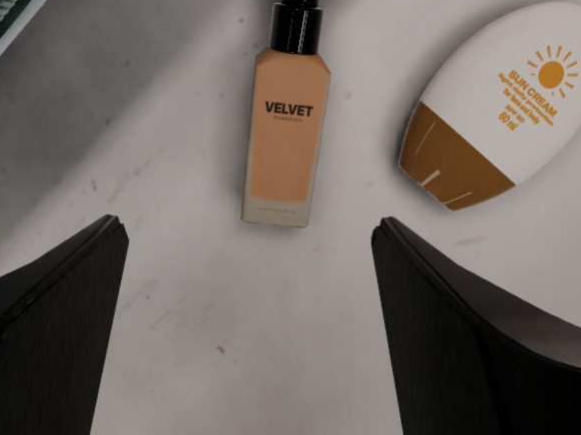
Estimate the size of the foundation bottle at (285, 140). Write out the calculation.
Physical size ≈ 8.4 cm
Opposite edges: (278, 225), (298, 7)
Size in the image = √((298 − 278)² + (225 − 7)²) = 219 px
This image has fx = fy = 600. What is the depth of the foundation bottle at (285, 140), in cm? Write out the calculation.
Distance from the camera = focal length × physical size ÷ size in the image = 600 × 8.4 ÷ 219 = 23.0 cm
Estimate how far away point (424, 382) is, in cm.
11.1
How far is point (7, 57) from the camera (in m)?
0.24
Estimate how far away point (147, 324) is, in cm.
29.0
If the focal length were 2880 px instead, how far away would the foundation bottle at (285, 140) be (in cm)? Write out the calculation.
Distance from the camera = focal length × physical size ÷ size in the image = 2880 × 8.4 ÷ 219 = 110.5 cm
